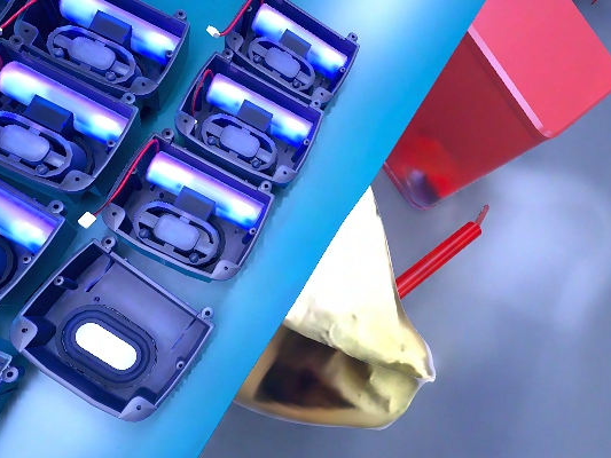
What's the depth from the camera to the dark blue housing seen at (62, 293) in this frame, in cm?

21.3 centimetres.

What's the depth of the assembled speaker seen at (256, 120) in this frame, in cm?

24.2 centimetres.

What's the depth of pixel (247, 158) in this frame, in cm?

23.4 centimetres.

